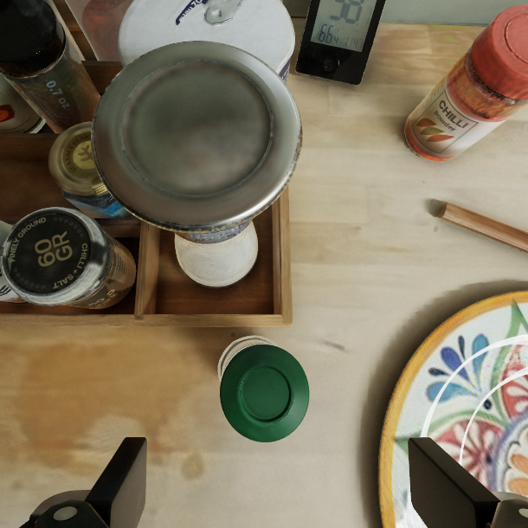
In the gripper's frame, what's the up/down move from the current aim to the surface at (14, 307) (centimetres)? Roughly is fine.
=> 3 up
In the gripper's frame, what's the up/down move from the current aim to the jar seen at (463, 117) (centimetres)? Roughly is fine.
=> 17 up
In the gripper's frame, what's the up/down move from the current aim to the surface at (402, 169) (centimetres)? Roughly is fine.
=> 15 up
